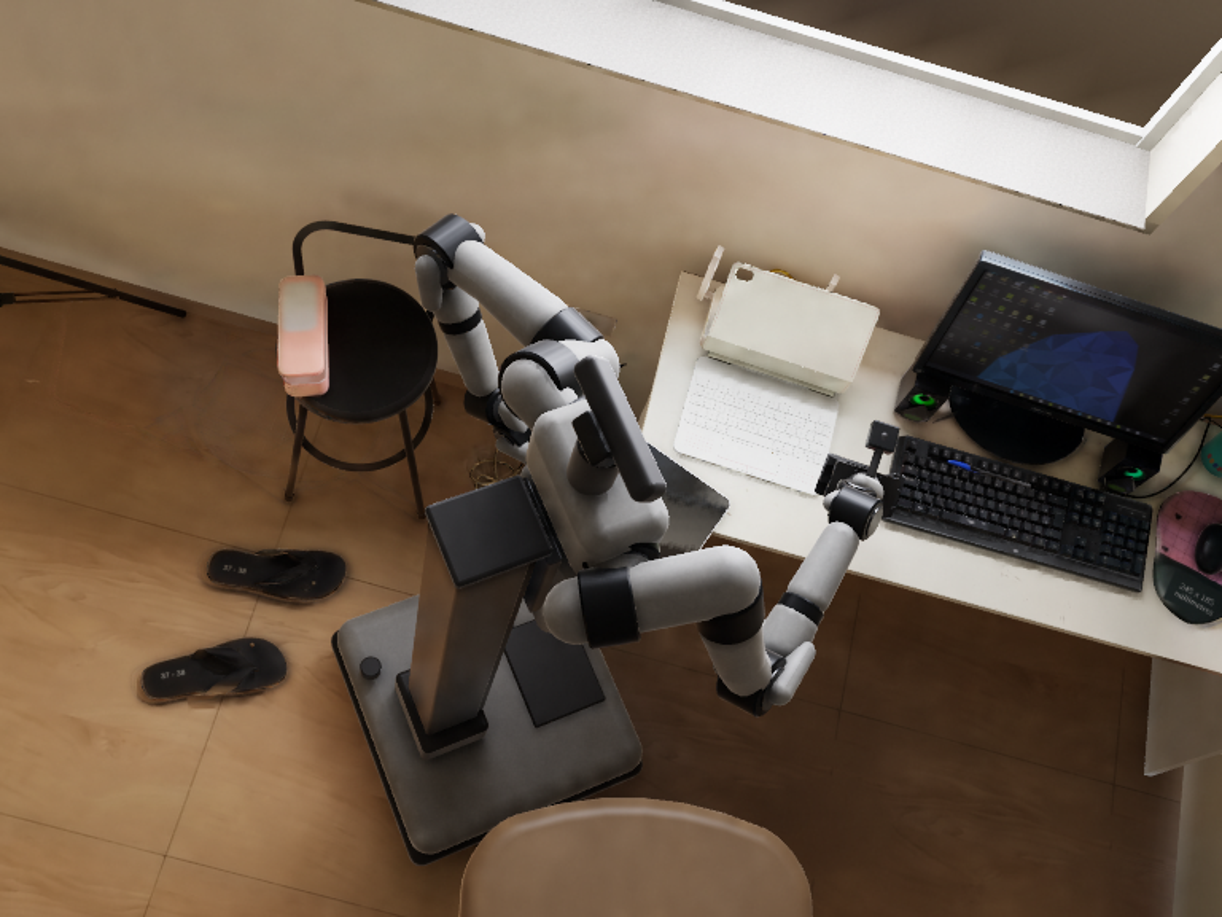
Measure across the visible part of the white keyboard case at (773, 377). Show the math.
Real size ≈ 32.6 cm
Endpoints: (742, 474), (805, 283)
Size in pixels = √((805 − 742)² + (474 − 283)²) = 201 px
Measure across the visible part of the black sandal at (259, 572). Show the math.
Real size ≈ 27.7 cm
Endpoints: (207, 570), (344, 577)
Size in pixels = √((344 − 207)² + (577 − 570)²) = 137 px
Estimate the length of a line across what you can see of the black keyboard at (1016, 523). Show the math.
Real size ≈ 15.3 cm
Endpoints: (1007, 556), (1031, 471)
Size in pixels = √((1031 − 1007)² + (556 − 471)²) = 88 px
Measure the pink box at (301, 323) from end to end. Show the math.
Real size ≈ 22.3 cm
Endpoints: (301, 275), (303, 396)
Size in pixels = √((303 − 301)² + (396 − 275)²) = 121 px
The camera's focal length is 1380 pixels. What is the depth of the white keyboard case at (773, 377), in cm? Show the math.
Distance = focal length × real size / size in pixels = 1380 × 32.6 / 201 = 223.8 cm
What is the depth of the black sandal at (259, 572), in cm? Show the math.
Distance = focal length × real size / size in pixels = 1380 × 27.7 / 137 = 279.0 cm
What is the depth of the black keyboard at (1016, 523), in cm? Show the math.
Distance = focal length × real size / size in pixels = 1380 × 15.3 / 88 = 239.9 cm
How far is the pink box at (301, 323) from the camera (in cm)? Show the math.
Distance = focal length × real size / size in pixels = 1380 × 22.3 / 121 = 254.3 cm
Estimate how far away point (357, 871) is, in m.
2.671
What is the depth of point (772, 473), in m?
2.266
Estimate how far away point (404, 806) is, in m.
2.555
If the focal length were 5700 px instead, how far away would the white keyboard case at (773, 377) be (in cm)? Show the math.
Distance = focal length × real size / size in pixels = 5700 × 32.6 / 201 = 924.5 cm
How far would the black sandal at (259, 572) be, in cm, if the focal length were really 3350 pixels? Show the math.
Distance = focal length × real size / size in pixels = 3350 × 27.7 / 137 = 677.3 cm
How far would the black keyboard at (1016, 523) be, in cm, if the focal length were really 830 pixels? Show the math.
Distance = focal length × real size / size in pixels = 830 × 15.3 / 88 = 144.3 cm
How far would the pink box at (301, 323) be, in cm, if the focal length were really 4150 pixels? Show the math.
Distance = focal length × real size / size in pixels = 4150 × 22.3 / 121 = 764.8 cm
